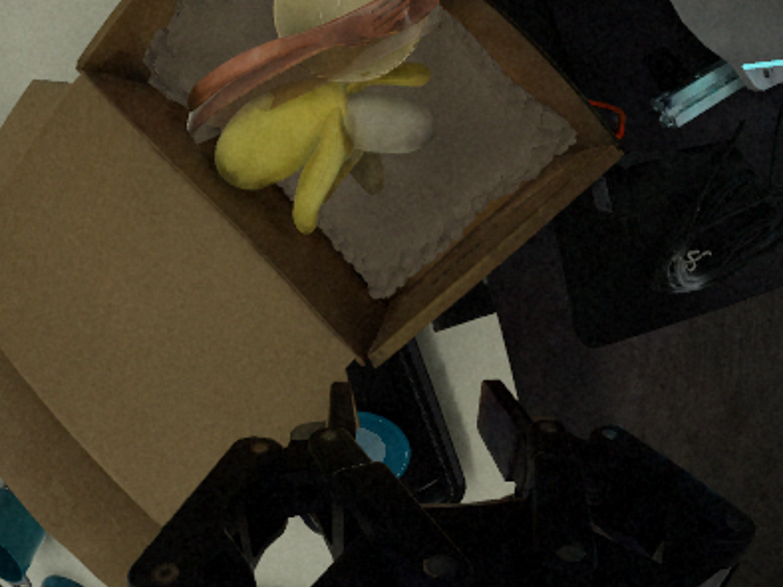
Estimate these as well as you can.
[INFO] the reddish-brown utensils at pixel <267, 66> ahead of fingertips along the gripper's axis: 8.9 cm
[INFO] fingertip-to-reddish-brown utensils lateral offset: left: 6.4 cm
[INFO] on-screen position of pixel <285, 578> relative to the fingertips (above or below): below
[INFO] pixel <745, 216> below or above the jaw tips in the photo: above
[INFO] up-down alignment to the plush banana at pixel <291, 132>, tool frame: up: 10.5 cm
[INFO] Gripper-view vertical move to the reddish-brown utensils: up
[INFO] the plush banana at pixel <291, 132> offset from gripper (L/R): left: 5.1 cm
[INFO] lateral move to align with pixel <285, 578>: left: 8.6 cm
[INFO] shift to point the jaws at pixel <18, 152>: left: 21.3 cm, up: 11.3 cm
